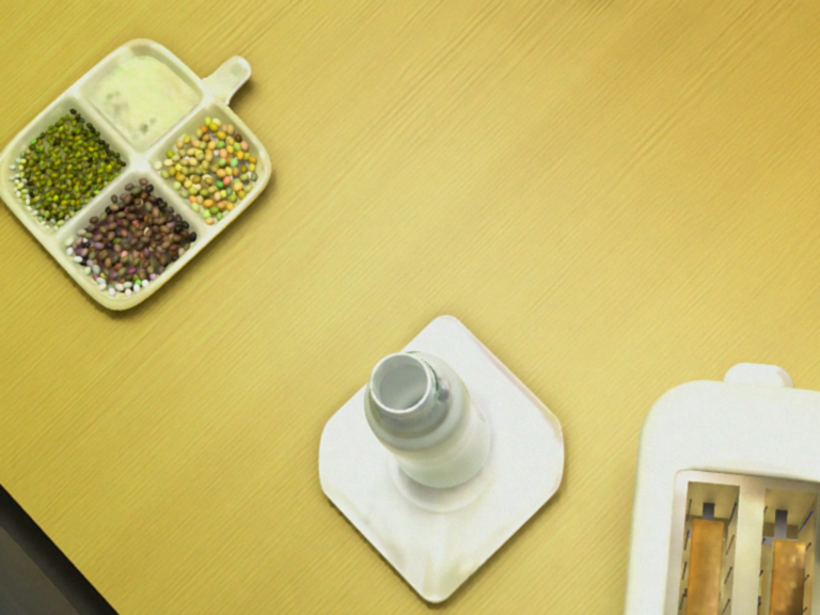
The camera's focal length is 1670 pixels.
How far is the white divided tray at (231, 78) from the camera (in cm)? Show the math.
True span ≈ 19.4 cm
Edges: (46, 248), (249, 64)
Span in the image = √((249 − 46)² + (248 − 64)²) = 274 px
Distance = focal length × true span / span in the image = 1670 × 19.4 / 274 = 118.2 cm
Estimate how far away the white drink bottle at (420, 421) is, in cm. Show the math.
True span ≈ 5.9 cm
Edges: (384, 446), (467, 390)
Span in the image = √((467 − 384)² + (446 − 390)²) = 100 px
Distance = focal length × true span / span in the image = 1670 × 5.9 / 100 = 98.5 cm
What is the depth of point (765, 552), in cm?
103.8
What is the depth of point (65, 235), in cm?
118.1
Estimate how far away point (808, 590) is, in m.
0.932
